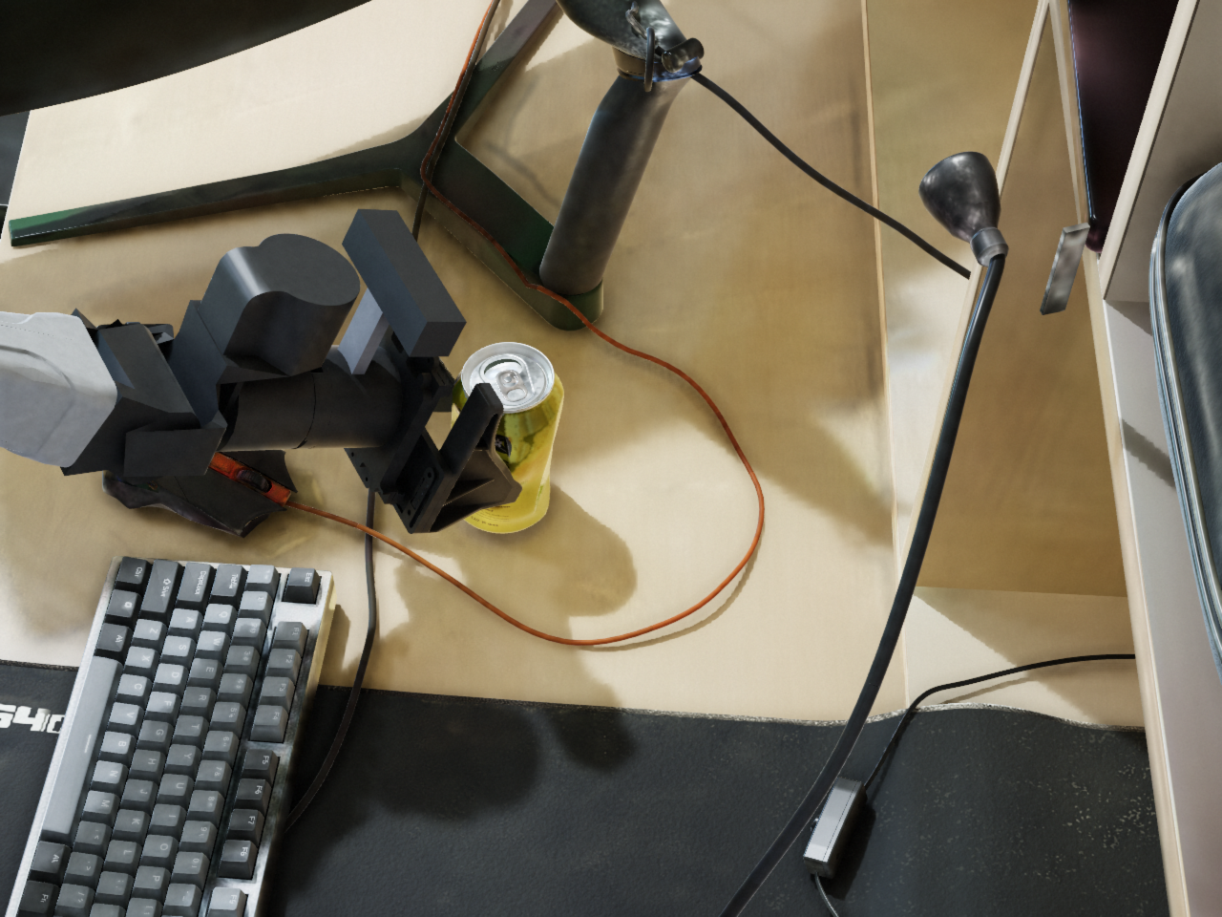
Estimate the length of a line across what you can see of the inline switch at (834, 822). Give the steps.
Real size ≈ 5.7 cm
Opposite edges: (813, 873), (853, 780)
Size in the image = √((853 - 813)² + (873 - 780)²) = 101 px
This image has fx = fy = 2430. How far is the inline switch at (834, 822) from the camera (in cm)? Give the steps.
Distance from the camera = focal length × real size / size in the image = 2430 × 5.7 / 101 = 137.1 cm
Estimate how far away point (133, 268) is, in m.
1.599
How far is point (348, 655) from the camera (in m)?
1.417
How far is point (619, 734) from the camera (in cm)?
138.8
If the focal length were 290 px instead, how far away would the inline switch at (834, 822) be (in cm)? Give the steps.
Distance from the camera = focal length × real size / size in the image = 290 × 5.7 / 101 = 16.4 cm
